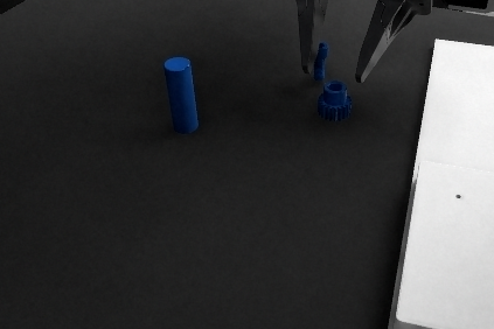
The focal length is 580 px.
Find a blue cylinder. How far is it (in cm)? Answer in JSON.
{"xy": [181, 70], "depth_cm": 35.3}
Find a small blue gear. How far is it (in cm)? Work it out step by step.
Pixel: (333, 107)
Edge pixels: (334, 80), (334, 121)
Size in pixels = 121 - 80 = 41 px
Actual size ~ 2.7 cm
Depth = focal length * actual size / size in pixels = 580 * 2.7 / 41 = 38.2 cm
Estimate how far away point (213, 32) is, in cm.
49.3
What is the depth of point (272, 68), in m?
0.446
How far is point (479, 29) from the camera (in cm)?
49.7
